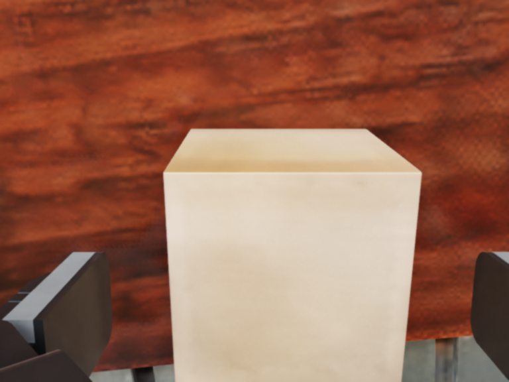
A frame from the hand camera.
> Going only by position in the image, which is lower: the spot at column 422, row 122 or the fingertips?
The fingertips
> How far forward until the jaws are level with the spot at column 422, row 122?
Approx. 2.2 inches
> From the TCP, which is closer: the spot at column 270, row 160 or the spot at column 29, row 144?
The spot at column 270, row 160
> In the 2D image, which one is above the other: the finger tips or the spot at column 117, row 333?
The finger tips
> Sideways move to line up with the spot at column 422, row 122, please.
Right 1.9 inches
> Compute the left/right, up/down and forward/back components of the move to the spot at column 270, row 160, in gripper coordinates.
Left 0.2 inches, up 1.1 inches, forward 0.4 inches
